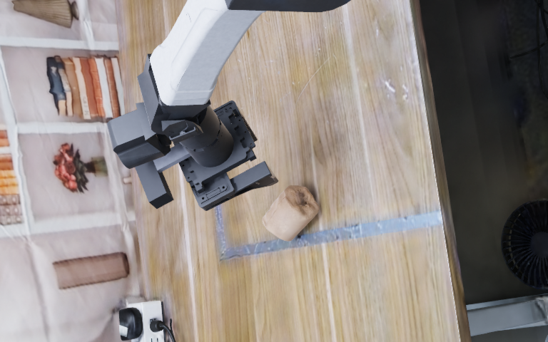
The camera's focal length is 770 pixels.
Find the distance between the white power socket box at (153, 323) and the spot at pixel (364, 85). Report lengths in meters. 0.63 metres
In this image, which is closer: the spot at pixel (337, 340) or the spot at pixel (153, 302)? the spot at pixel (337, 340)
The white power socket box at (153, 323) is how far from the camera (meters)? 1.45 metres
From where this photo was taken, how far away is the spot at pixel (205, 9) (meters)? 0.71 metres
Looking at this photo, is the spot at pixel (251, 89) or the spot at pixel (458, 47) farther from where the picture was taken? the spot at pixel (458, 47)
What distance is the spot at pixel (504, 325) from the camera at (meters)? 1.66 metres
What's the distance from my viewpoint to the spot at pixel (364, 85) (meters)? 1.11 metres
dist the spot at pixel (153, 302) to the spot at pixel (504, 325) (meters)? 0.75 metres
